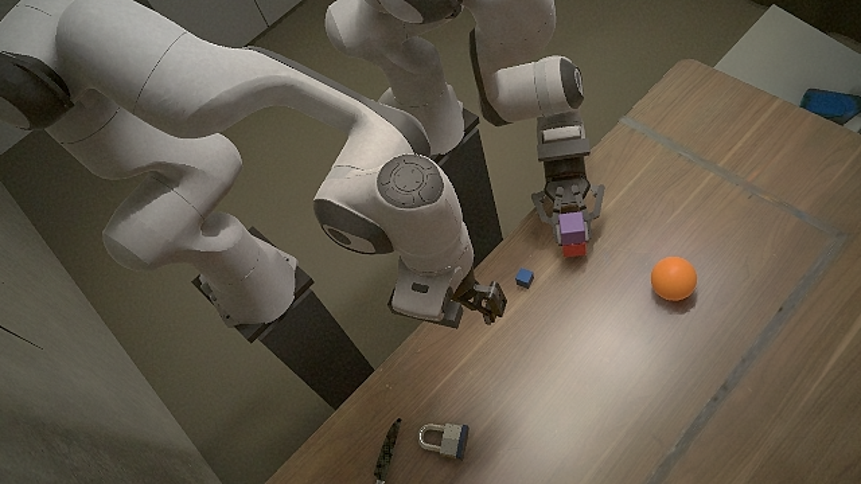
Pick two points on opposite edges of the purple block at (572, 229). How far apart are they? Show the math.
Physical size ≈ 5.7 cm
Edge pixels: (570, 212), (574, 244)
Size in pixels = sqrt((574 - 570)^2 + (244 - 212)^2) = 32 px
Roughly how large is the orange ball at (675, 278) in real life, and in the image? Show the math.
Physical size ≈ 7.2 cm
Edge pixels: (651, 278), (696, 278)
Size in pixels = 696 - 651 = 45 px
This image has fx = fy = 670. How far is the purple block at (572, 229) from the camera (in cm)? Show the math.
Depth = focal length * physical size / size in pixels = 670 * 5.7 / 32 = 119.3 cm
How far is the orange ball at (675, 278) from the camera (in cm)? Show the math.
Depth = focal length * physical size / size in pixels = 670 * 7.2 / 45 = 107.2 cm
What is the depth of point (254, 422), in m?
2.159
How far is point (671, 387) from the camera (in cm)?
109.3
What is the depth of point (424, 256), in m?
0.769
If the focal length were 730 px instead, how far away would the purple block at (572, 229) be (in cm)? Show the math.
Depth = focal length * physical size / size in pixels = 730 * 5.7 / 32 = 130.0 cm
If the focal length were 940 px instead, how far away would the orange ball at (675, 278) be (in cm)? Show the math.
Depth = focal length * physical size / size in pixels = 940 * 7.2 / 45 = 150.4 cm
